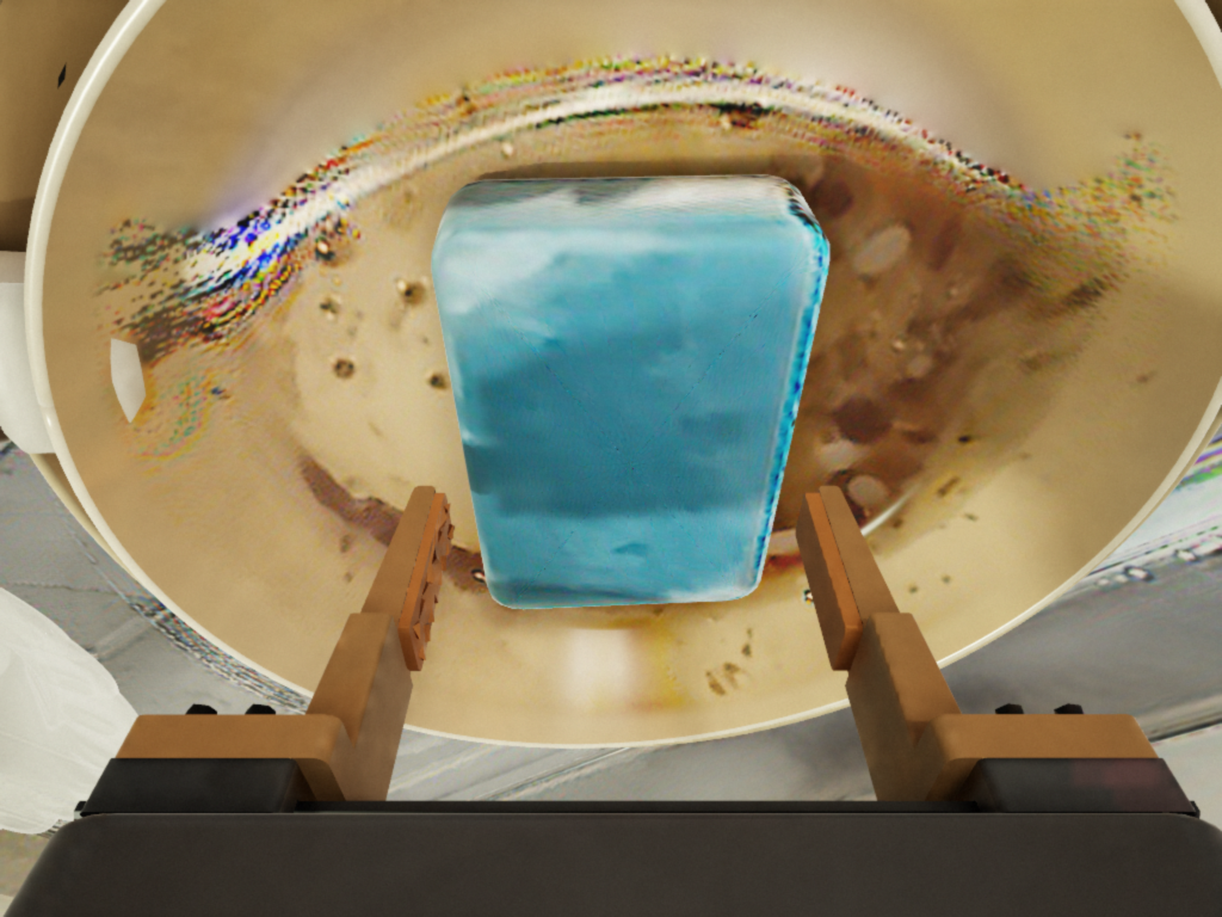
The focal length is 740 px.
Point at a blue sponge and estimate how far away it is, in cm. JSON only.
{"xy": [550, 320], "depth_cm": 13.6}
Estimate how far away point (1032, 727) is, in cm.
9.5
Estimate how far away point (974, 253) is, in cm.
16.0
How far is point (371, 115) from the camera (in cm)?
13.5
